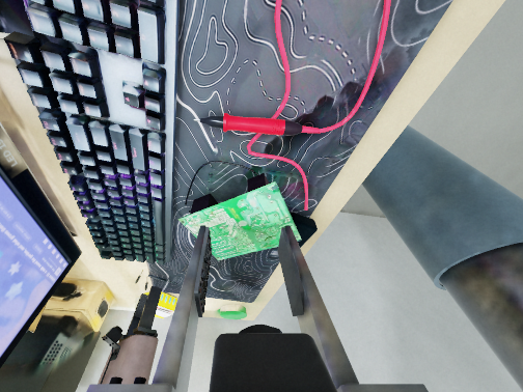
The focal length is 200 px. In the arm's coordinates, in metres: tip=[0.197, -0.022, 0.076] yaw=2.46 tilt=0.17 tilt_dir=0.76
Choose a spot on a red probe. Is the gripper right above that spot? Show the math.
Red probe: pixel (272, 129)
Where the gripper would land: (243, 146)
Gap right in the image: about 0.031 m
Gap up in the image: about 0.030 m
Image right, in the arm's axes = (cos(yaw), sin(yaw)) = (cos(2.46), sin(2.46)) = (-0.777, 0.630)
Image up, in the arm's axes = (-sin(yaw), cos(yaw)) = (-0.630, -0.777)
Move = gap right * image right + gap up * image up = 0.031 * (-0.777, 0.630) + 0.030 * (-0.630, -0.777) = (-0.043, -0.004) m
New position = tip + move = (0.197, -0.022) + (-0.043, -0.004) = (0.154, -0.026) m
Distance to move = sqrt((-0.043)^2 + (-0.004)^2) = 0.043 m
Lined up (within 0.02 m)? 0.043 >= 0.02, so no
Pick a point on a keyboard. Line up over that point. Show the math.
Keyboard: pixel (108, 35)
Where the gripper would land: (243, 146)
Gap right in the image: about -0.109 m
Gap up in the image: about 0.109 m
Image right, in the arm's axes = (cos(yaw), sin(yaw)) = (cos(2.46), sin(2.46)) = (-0.777, 0.630)
Image up, in the arm's axes = (-sin(yaw), cos(yaw)) = (-0.630, -0.777)
Move = gap right * image right + gap up * image up = -0.109 * (-0.777, 0.630) + 0.109 * (-0.630, -0.777) = (0.016, -0.153) m
New position = tip + move = (0.197, -0.022) + (0.016, -0.153) = (0.213, -0.175) m
Distance to move = sqrt(0.016^2 + (-0.153)^2) = 0.154 m
Lined up already (within 0.02 m)? 0.154 >= 0.02, so no
